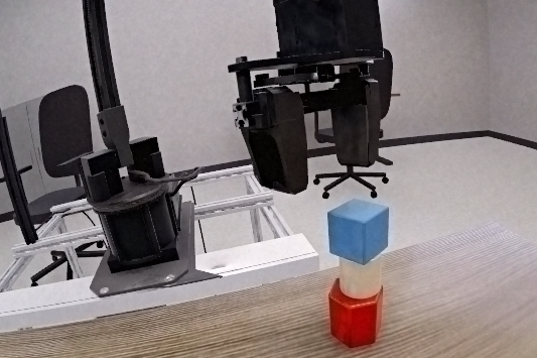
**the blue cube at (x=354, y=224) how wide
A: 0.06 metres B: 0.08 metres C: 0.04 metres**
C

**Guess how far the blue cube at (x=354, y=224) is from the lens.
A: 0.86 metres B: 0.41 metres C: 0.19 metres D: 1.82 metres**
C

